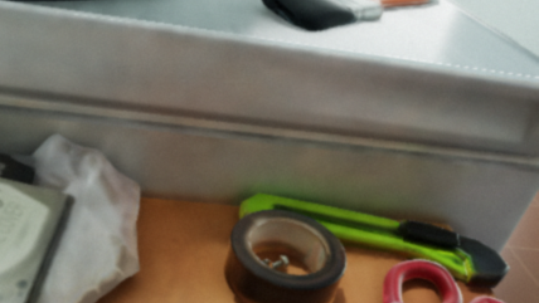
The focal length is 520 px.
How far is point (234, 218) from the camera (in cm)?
31.1
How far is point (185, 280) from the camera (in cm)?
26.2
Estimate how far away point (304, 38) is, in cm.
29.5
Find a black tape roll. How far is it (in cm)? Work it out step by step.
Pixel: (317, 286)
Edges: (228, 246), (339, 283)
Span in the image = sqrt((339 - 228)^2 + (283 - 246)^2) = 117 px
Actual span: about 5.6 cm
Distance from the camera = focal length * actual span / span in the image = 520 * 5.6 / 117 = 24.9 cm
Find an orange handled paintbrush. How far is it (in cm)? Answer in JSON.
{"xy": [321, 9], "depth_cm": 31.5}
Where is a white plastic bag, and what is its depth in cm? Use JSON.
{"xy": [112, 205], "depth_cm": 27.3}
